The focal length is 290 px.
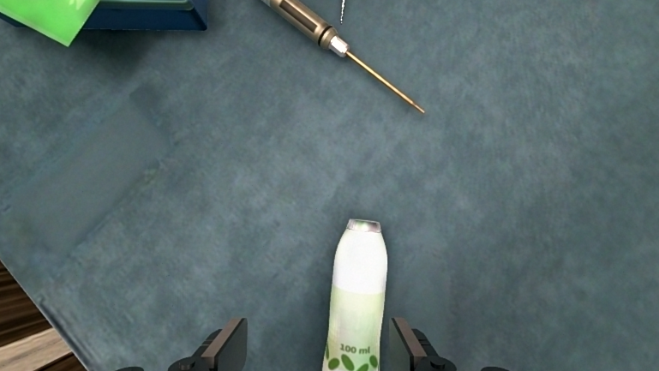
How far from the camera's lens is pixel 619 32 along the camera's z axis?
241mm

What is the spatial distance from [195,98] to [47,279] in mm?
172

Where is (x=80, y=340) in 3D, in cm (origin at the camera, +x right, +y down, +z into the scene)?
(-18.0, 11.1, 22.1)

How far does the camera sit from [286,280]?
22.6 centimetres

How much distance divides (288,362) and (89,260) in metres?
0.167

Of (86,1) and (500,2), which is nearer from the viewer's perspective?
(86,1)

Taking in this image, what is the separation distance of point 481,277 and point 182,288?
0.225 meters

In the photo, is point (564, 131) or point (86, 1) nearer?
point (86, 1)

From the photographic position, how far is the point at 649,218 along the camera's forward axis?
233 mm

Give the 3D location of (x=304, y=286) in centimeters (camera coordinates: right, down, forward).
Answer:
(-1.9, 7.5, 22.6)

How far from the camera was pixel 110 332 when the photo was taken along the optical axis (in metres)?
0.222

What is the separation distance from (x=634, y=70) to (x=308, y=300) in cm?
32.7

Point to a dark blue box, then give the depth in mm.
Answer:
[164, 21], 222 mm

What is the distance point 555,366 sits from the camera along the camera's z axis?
8.88 inches

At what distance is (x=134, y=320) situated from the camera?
22.2 centimetres

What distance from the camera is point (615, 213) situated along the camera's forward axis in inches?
9.16

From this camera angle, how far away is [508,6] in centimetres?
24.1
